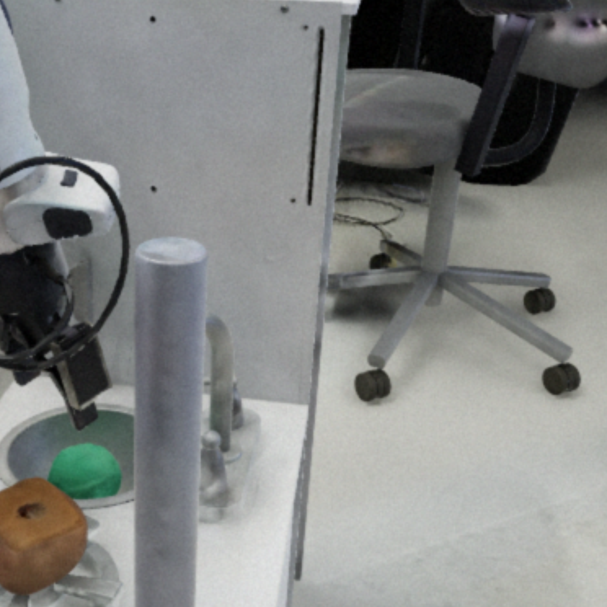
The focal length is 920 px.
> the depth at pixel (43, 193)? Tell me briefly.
Around 59.8 centimetres.
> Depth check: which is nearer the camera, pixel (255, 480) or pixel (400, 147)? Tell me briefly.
Pixel (255, 480) is closer to the camera.
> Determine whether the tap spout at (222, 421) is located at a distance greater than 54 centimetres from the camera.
yep
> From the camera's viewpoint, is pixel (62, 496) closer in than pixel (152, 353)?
nope
